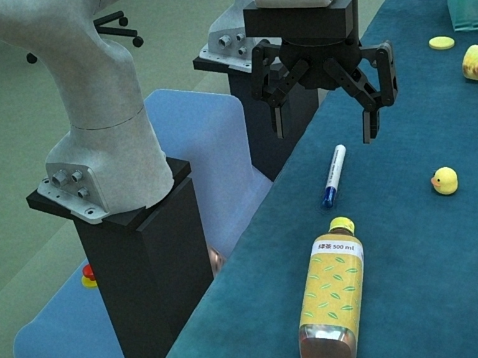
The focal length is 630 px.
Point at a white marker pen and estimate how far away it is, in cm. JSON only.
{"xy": [340, 151], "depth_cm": 97.9}
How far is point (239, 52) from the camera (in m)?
1.266
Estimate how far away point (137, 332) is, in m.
1.102
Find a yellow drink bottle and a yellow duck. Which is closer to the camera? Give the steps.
Yellow drink bottle: at (342, 276), depth ≈ 69.9 cm
Yellow duck: at (445, 179), depth ≈ 86.9 cm
Compare the depths: 69.9 < 86.9
Answer: yellow drink bottle
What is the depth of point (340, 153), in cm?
97.5
